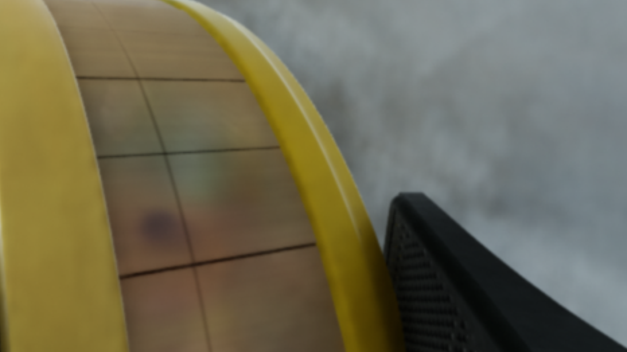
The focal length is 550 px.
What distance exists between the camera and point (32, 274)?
0.224ft

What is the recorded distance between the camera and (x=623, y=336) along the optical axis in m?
0.109

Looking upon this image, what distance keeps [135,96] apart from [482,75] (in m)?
0.067

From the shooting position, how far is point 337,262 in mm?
98

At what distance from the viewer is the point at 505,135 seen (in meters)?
0.113

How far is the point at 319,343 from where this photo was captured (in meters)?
0.093

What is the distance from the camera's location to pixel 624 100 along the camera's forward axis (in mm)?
98

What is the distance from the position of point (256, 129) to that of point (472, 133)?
4.5 centimetres

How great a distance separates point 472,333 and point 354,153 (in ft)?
0.223

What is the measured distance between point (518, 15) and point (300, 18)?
0.184 feet

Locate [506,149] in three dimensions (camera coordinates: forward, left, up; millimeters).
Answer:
(114, -36, 6)

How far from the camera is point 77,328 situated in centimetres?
6.9

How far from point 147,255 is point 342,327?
0.035 meters

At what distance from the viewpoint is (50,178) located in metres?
0.075

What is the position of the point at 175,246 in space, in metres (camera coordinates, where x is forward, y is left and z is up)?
(0.083, 0.021, -0.011)

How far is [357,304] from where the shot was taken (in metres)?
0.098

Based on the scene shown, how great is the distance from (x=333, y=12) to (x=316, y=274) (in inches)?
2.68

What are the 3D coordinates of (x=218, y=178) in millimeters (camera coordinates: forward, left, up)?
(94, 16, 0)
